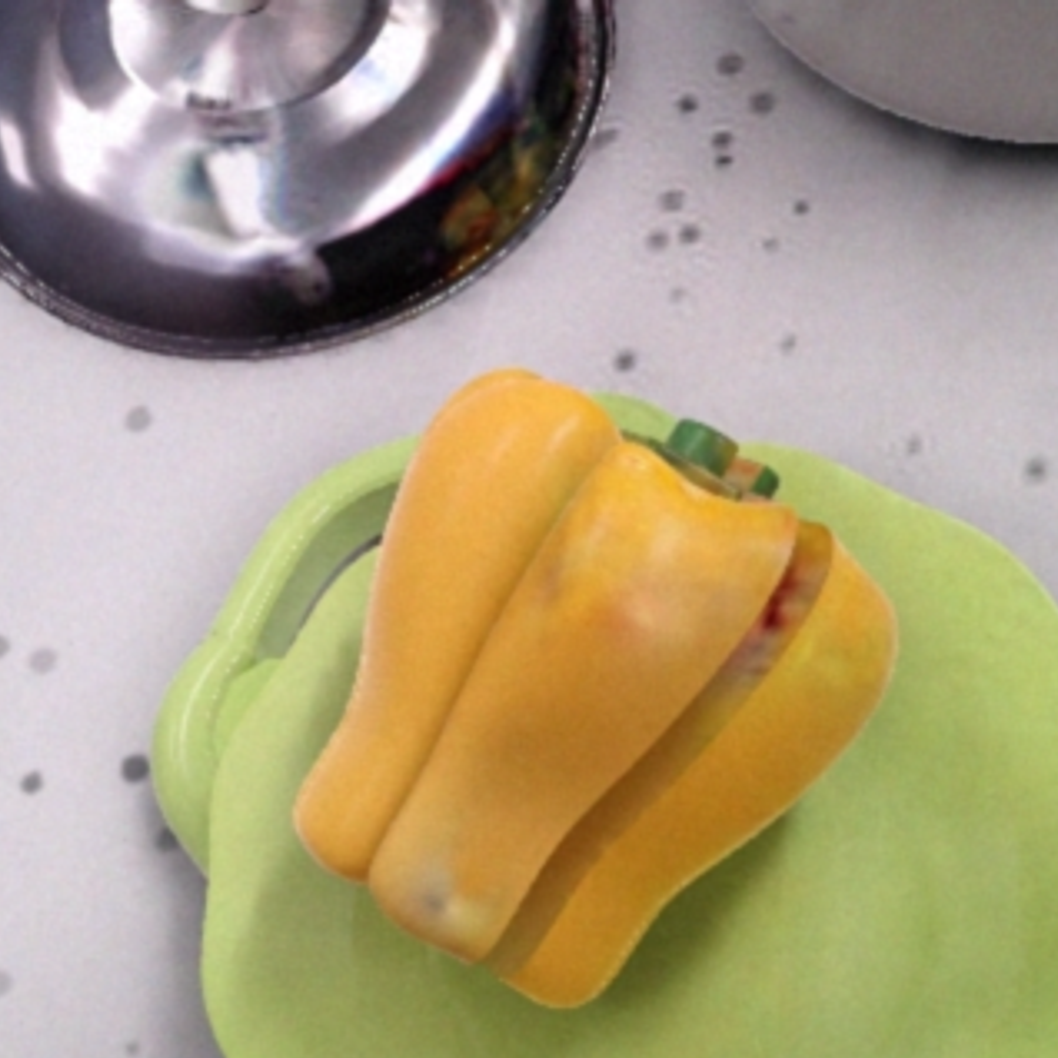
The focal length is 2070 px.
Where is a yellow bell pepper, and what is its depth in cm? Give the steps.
Position in the image: (650, 560)
Endpoints: (323, 868), (656, 439)
Span in pixels = sqrt((656 - 323)^2 + (868 - 439)^2) = 543 px
Actual span: about 4.8 cm
Distance = focal length * actual span / span in pixels = 2070 * 4.8 / 543 = 18.3 cm
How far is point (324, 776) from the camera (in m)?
0.189
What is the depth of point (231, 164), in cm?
25.5
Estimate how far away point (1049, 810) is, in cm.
20.4
